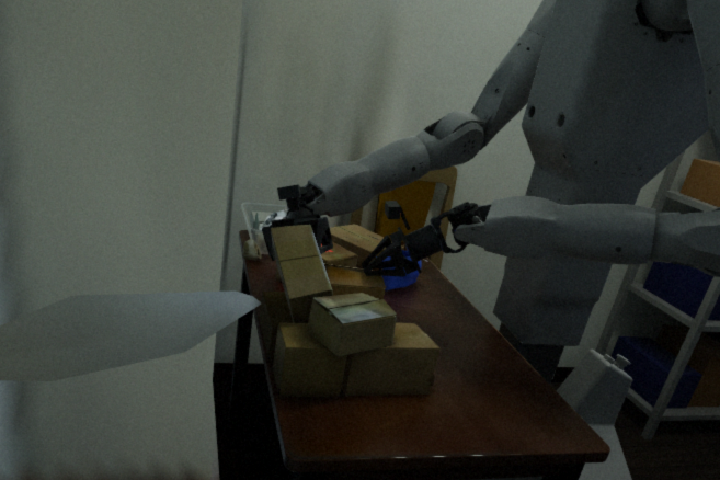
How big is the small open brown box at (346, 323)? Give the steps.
True span ≈ 14.8 cm
Endpoints: (306, 328), (395, 319)
Span in the image = sqrt((395 - 306)^2 + (328 - 319)^2) = 89 px
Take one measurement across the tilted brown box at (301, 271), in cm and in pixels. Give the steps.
True span ≈ 7.8 cm
Endpoints: (280, 278), (324, 265)
Span in the image = sqrt((324 - 280)^2 + (278 - 265)^2) = 46 px
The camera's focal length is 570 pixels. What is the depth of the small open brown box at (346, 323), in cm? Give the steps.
Distance = focal length * true span / span in the image = 570 * 14.8 / 89 = 94.8 cm
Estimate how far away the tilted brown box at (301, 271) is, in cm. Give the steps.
Distance = focal length * true span / span in the image = 570 * 7.8 / 46 = 96.7 cm
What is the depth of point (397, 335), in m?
1.006
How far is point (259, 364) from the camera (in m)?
2.314
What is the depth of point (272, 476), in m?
1.859
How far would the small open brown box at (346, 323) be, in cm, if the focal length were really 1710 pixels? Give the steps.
Distance = focal length * true span / span in the image = 1710 * 14.8 / 89 = 284.4 cm
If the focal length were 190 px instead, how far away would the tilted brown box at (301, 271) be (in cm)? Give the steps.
Distance = focal length * true span / span in the image = 190 * 7.8 / 46 = 32.2 cm
